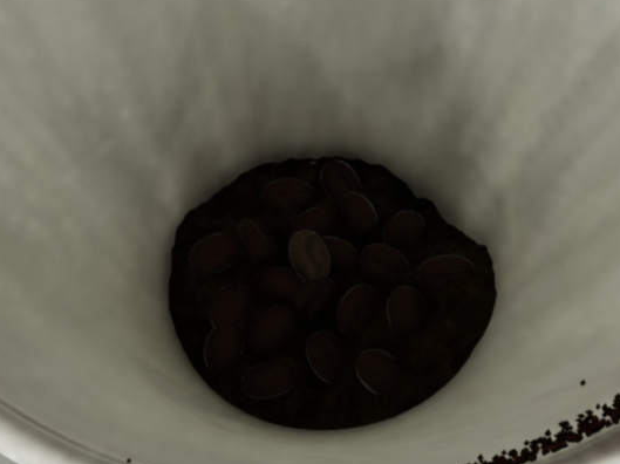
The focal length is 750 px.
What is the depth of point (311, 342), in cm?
14.7
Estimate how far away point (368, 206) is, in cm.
15.7
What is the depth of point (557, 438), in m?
0.053
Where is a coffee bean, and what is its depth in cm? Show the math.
Pixel: (310, 250)
Edge pixels: (300, 231), (316, 278)
Apparent span = sqrt((316 - 300)^2 + (278 - 231)^2) = 50 px
Actual span: about 1.0 cm
Distance from the camera = focal length * actual span / apparent span = 750 * 1.0 / 50 = 15.0 cm
